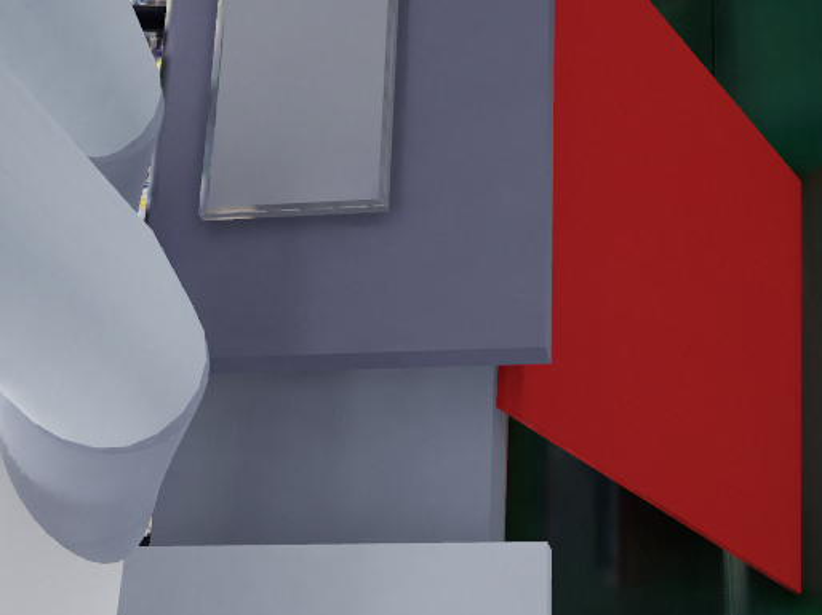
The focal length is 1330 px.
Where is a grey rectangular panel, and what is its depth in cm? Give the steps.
Location: (295, 74)
Opposite edges: (212, 67), (394, 76)
Size in pixels = √((394 − 212)² + (76 − 67)²) = 182 px
Physical size ≈ 9.9 cm
Distance from the camera = focal length × physical size ÷ size in pixels = 1330 × 9.9 ÷ 182 = 72.3 cm
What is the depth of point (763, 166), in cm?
108.3
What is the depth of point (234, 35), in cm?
70.4
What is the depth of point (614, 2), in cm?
86.0
